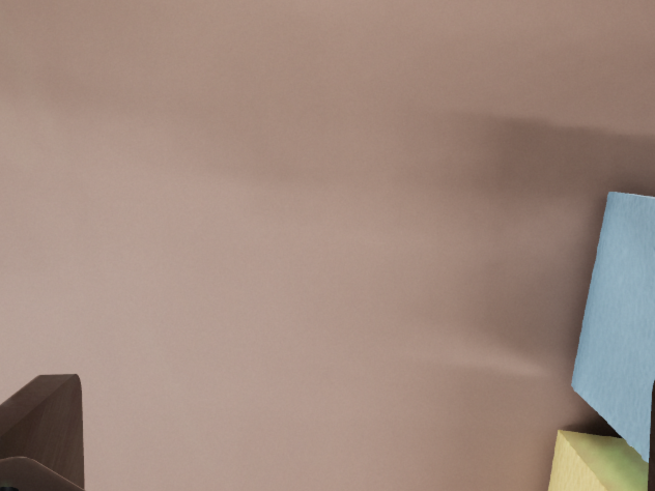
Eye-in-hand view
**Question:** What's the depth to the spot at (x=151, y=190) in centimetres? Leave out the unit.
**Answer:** 24.2

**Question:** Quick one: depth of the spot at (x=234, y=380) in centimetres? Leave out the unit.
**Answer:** 24.9

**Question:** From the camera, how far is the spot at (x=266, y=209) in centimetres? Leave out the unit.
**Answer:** 24.3

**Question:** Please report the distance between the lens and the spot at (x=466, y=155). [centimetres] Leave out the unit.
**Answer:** 24.1

